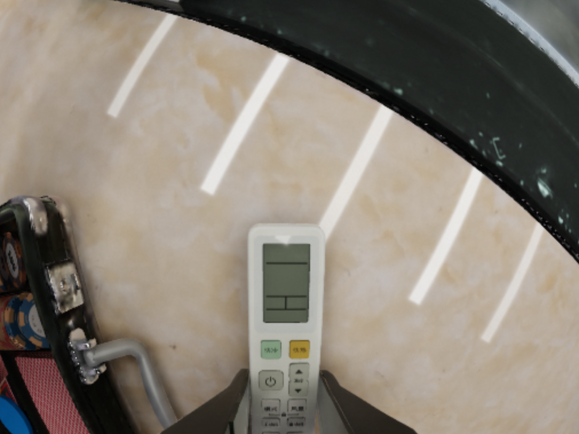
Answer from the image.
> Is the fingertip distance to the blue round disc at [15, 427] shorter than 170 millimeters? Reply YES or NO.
NO.
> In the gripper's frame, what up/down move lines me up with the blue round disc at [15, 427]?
85 millimeters down.
